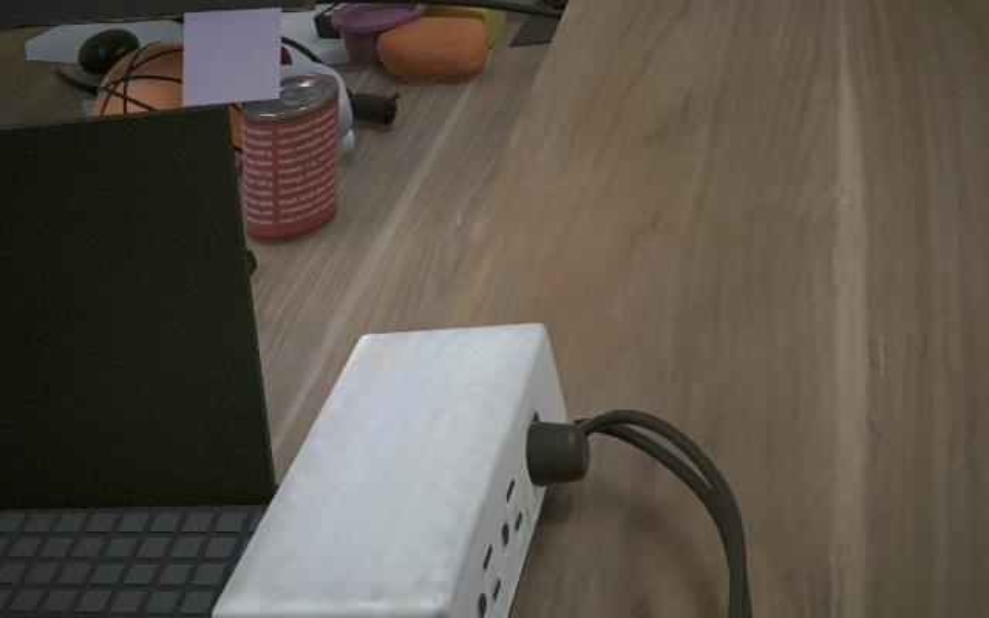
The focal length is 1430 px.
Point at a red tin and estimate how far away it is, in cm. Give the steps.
Position in the image: (272, 207)
Edges: (290, 76), (290, 243)
Apparent span = 243 - 76 = 167 px
Real span: about 11.7 cm
Distance from the camera = focal length * real span / apparent span = 1430 * 11.7 / 167 = 100.2 cm
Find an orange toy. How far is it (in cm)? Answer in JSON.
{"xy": [399, 53], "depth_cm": 119.7}
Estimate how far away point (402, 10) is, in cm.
128.5
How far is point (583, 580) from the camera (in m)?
0.45
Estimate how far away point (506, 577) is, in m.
0.43
